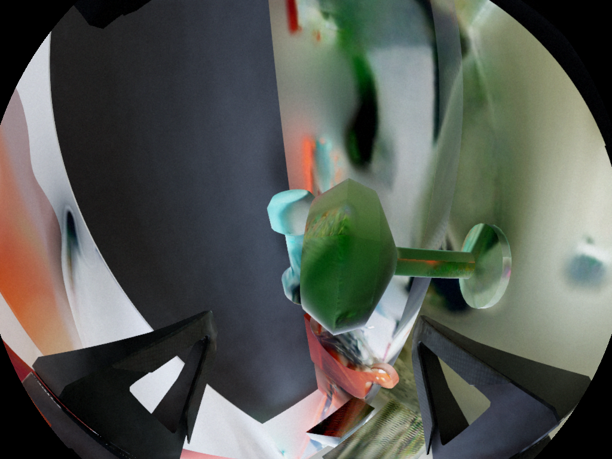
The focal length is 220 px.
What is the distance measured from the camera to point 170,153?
0.243 metres

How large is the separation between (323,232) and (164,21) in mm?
332

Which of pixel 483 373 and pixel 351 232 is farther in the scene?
pixel 351 232

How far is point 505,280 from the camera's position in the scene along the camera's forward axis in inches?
5.49

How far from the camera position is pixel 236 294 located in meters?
0.396

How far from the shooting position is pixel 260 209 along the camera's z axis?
0.362 m

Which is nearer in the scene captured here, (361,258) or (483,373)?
(483,373)

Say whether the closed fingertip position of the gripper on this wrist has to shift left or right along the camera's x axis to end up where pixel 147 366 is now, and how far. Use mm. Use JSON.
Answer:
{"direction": "left", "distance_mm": 51}

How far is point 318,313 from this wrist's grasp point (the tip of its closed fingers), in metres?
0.075

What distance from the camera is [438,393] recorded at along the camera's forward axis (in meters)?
0.061

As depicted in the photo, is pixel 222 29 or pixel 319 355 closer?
pixel 222 29

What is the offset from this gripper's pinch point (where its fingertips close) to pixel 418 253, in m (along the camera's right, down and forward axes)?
(0.101, -0.023, 0.097)

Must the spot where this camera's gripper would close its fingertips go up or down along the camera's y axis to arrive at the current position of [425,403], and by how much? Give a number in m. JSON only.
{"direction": "down", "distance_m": 0.024}

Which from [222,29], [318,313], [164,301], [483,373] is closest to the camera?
[483,373]

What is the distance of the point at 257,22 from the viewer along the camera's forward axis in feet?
0.733

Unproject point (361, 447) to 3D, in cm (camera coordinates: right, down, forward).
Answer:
(14.8, 57.9, 37.6)

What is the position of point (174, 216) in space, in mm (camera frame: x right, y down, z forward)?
(-186, -19, 277)

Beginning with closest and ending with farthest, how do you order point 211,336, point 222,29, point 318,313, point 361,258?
point 211,336 < point 361,258 < point 318,313 < point 222,29

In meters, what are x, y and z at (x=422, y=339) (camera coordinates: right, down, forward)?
(0.049, 0.046, 0.077)

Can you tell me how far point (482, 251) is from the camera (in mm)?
168

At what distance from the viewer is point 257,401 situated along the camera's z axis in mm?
614

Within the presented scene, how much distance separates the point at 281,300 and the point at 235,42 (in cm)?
49.4

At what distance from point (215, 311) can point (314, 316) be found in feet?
0.924

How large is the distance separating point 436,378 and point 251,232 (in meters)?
0.339

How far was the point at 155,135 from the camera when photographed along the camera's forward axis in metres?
0.220

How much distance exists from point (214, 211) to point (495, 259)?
0.354m

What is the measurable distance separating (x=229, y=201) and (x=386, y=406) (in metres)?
0.678
